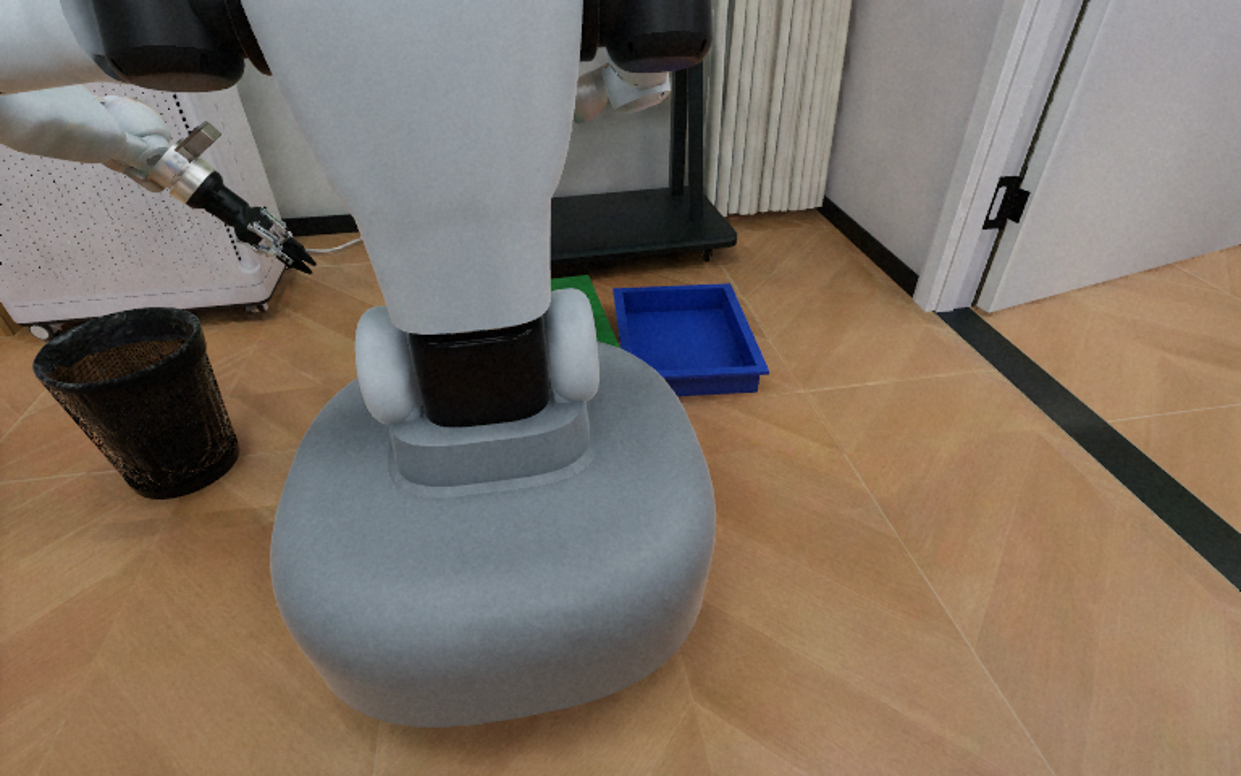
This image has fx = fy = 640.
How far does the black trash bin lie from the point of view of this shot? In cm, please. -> 104
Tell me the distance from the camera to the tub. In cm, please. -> 153
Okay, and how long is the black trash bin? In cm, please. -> 33
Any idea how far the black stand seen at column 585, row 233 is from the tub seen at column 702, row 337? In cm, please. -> 51
